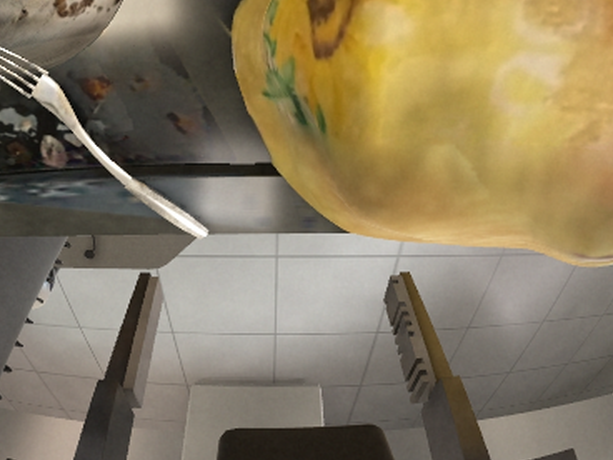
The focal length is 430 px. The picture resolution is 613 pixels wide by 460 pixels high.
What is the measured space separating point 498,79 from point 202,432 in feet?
6.363

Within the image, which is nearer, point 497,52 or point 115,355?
point 115,355

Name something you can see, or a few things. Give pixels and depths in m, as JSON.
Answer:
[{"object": "steel fork", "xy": [162, 204], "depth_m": 0.289}]

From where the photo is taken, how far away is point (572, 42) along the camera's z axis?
0.124 m

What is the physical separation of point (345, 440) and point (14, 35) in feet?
1.522

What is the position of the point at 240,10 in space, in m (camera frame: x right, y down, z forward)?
(-0.036, -0.130, 0.228)

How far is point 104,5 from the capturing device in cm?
33.6

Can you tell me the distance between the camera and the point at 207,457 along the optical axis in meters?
1.636

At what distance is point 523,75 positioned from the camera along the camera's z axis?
13.3cm

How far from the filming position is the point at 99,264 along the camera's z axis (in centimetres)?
98.4

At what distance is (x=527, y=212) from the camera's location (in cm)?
17.9

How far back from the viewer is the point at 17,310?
0.479m

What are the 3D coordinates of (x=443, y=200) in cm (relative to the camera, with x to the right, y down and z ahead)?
(6.0, -1.3, 17.8)

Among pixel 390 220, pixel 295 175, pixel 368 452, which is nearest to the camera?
pixel 368 452

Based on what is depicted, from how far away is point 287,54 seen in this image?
0.183 m

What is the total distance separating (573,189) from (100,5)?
407 millimetres

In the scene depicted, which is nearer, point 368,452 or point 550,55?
point 368,452
